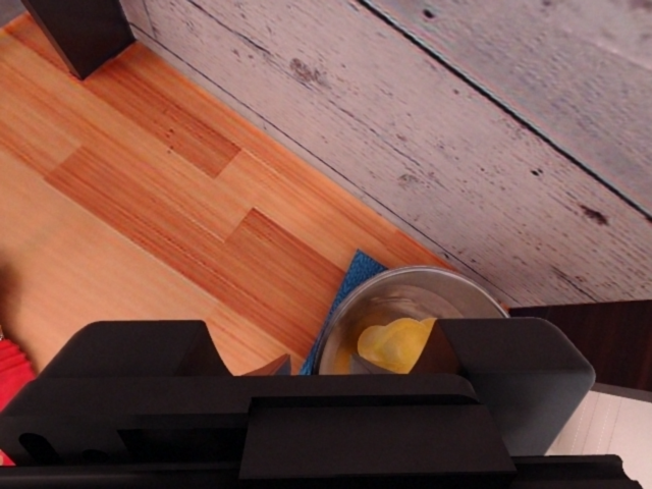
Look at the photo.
Checking: how far is the spot at pixel (x=197, y=167) from the spot at pixel (x=330, y=350) in centimeters? Digits only. -> 14.5
Depth to the spot at pixel (x=478, y=50), please. Report lengths in centimeters. Digits only. -> 10.5
What is the true 3D distance from the spot at pixel (x=478, y=50) to the spot at pixel (x=50, y=73) in centimeters? Digits only. -> 25.2
Q: distance between the spot at pixel (x=336, y=325) and the spot at pixel (x=499, y=20) in centimeters? Digits only. -> 15.8
Does the spot at pixel (x=197, y=167) lie beyond 13 cm of the camera? -> Yes.
The spot at pixel (x=50, y=73): more than 11 cm from the lens or not? -> Yes.
Give me the depth of the spot at pixel (x=336, y=325). Report lengths in centimeters. Digits only. -> 19.3
